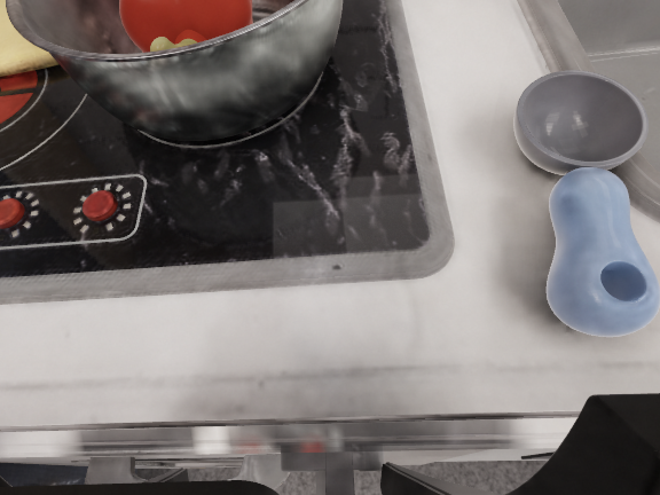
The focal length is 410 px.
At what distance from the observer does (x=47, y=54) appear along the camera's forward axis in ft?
0.598

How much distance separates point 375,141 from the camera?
0.151 m

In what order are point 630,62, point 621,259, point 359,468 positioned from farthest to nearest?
point 630,62
point 359,468
point 621,259

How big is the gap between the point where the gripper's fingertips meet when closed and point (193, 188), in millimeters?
108

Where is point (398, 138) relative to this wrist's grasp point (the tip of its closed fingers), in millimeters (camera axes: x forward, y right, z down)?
(6, 40, -121)

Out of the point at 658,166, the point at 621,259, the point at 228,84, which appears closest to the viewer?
the point at 621,259

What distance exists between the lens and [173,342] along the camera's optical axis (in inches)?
4.86

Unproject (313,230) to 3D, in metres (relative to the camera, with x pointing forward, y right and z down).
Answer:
(0.135, -0.006, -0.005)

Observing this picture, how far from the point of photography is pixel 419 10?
7.62 inches

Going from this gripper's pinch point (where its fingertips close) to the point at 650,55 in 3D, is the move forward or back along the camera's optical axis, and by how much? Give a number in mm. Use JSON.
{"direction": "forward", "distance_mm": 113}

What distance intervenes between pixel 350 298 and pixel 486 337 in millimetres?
40

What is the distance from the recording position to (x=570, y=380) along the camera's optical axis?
0.112 m

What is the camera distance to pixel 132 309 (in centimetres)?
12.9

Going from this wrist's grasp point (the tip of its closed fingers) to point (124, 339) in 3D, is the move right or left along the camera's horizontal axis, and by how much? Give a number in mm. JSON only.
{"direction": "left", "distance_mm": 48}

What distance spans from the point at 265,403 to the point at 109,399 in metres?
0.046

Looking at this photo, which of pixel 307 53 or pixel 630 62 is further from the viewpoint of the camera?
pixel 630 62

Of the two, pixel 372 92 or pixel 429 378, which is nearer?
pixel 429 378

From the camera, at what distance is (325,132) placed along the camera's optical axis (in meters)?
0.155

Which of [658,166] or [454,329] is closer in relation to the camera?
[454,329]

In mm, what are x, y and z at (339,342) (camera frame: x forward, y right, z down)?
(121, 3, 28)

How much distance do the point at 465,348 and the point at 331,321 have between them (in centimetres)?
3.8

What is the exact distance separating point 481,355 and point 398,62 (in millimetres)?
119

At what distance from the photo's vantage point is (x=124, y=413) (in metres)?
0.114

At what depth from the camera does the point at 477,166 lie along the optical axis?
5.82 inches

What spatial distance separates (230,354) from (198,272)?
0.028 m

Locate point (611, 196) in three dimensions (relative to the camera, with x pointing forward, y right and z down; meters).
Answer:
(0.114, 0.073, -0.013)

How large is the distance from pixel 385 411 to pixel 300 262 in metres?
0.049
